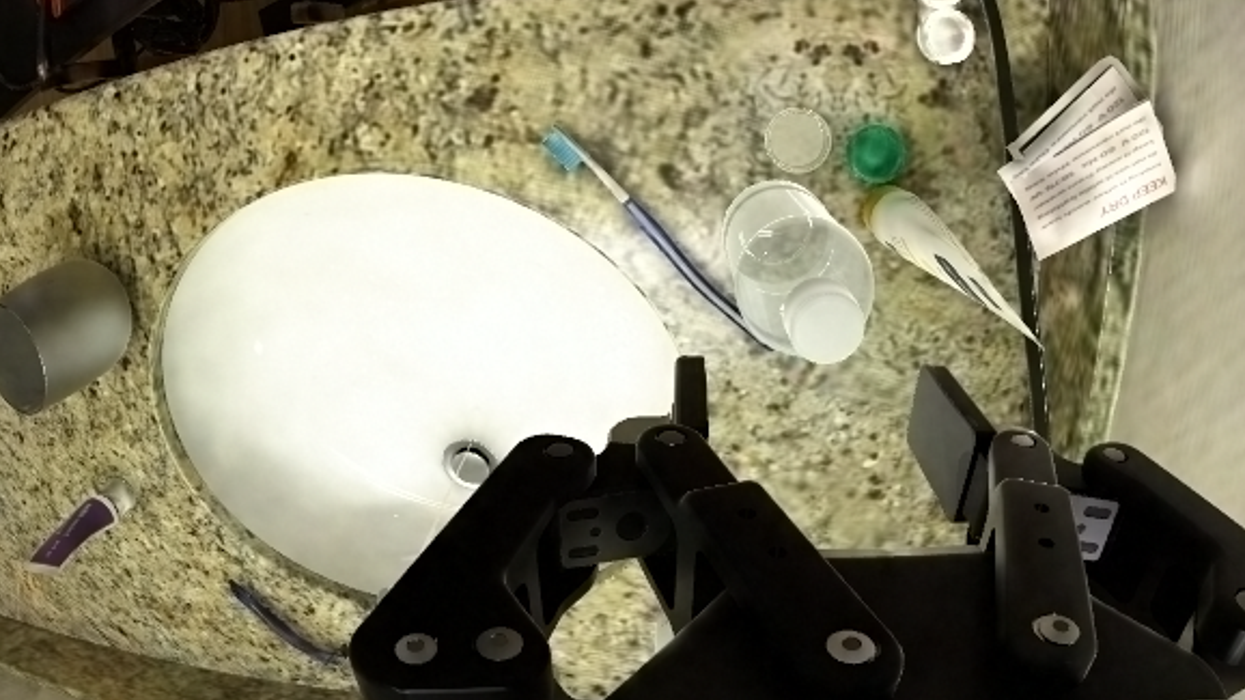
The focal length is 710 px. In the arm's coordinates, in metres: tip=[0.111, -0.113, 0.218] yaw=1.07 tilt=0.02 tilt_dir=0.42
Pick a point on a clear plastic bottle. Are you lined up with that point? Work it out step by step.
Clear plastic bottle: at (787, 246)
Going straight down, the gripper lands at: (756, 257)
Gap right in the image: about 0.011 m
Gap up in the image: about 0.007 m
Image right, in the arm's axes = (cos(yaw), sin(yaw)) = (cos(1.07), sin(1.07)) = (0.480, 0.877)
Image up, in the arm's axes = (-sin(yaw), cos(yaw)) = (-0.877, 0.480)
Move = gap right * image right + gap up * image up = 0.011 * (0.480, 0.877) + 0.007 * (-0.877, 0.480) = (-0.001, 0.013) m
Goal = tip + move = (0.111, -0.113) + (-0.001, 0.013) = (0.110, -0.100) m
Distance to move = sqrt((-0.001)^2 + 0.013^2) = 0.013 m
Lined up (within 0.02 m)? 0.013 < 0.02, so yes
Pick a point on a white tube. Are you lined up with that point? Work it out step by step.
White tube: at (925, 238)
Going straight down, the gripper lands at: (756, 257)
Gap right in the image: about 0.071 m
Gap up in the image: about 0.012 m
Image right, in the arm's axes = (cos(yaw), sin(yaw)) = (cos(1.07), sin(1.07)) = (0.480, 0.877)
Image up, in the arm's axes = (-sin(yaw), cos(yaw)) = (-0.877, 0.480)
Move = gap right * image right + gap up * image up = 0.071 * (0.480, 0.877) + 0.012 * (-0.877, 0.480) = (0.024, 0.068) m
Goal = tip + move = (0.111, -0.113) + (0.024, 0.068) = (0.135, -0.045) m
Distance to move = sqrt(0.024^2 + 0.068^2) = 0.072 m
Lined up (within 0.02 m)? 0.072 >= 0.02, so no
